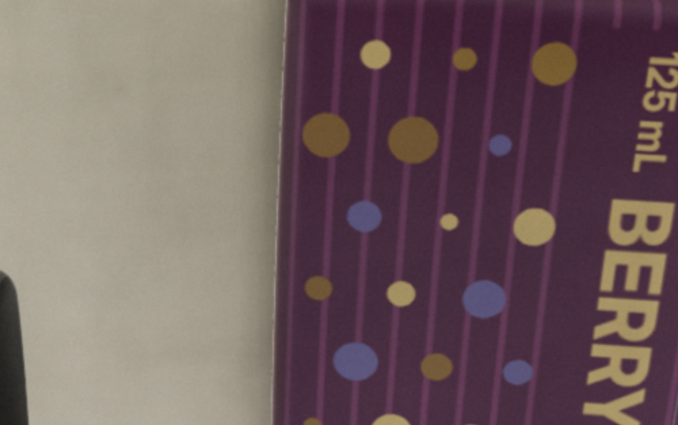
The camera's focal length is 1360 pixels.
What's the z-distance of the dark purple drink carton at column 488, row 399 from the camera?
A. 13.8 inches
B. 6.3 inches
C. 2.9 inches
B

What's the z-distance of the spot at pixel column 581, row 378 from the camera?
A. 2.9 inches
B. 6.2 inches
B

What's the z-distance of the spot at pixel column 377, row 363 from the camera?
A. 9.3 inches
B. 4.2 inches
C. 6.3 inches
C

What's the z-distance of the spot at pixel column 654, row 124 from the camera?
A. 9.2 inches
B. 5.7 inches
B

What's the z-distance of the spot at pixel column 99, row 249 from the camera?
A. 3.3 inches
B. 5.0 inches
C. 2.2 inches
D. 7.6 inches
D

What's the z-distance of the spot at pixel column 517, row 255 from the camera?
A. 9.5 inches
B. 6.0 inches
B

